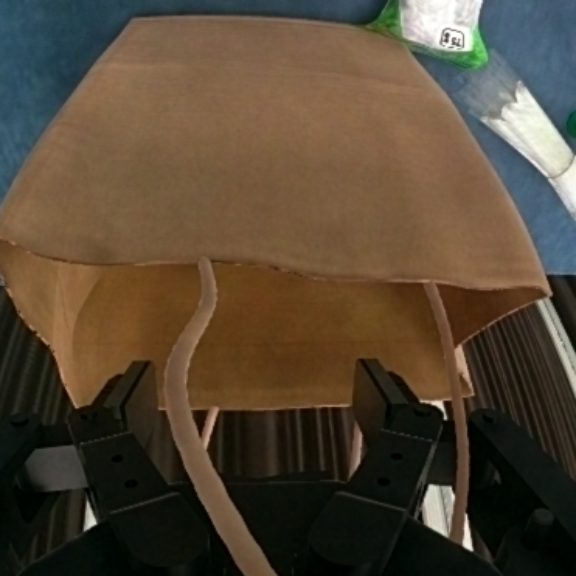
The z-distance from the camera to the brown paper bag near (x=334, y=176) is 16.1 cm.
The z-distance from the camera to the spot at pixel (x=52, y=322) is 14.9 cm.
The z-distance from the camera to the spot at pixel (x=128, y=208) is 12.8 cm.
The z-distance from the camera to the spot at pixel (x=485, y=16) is 29.3 cm.
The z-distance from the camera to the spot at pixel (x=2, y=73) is 28.2 cm.
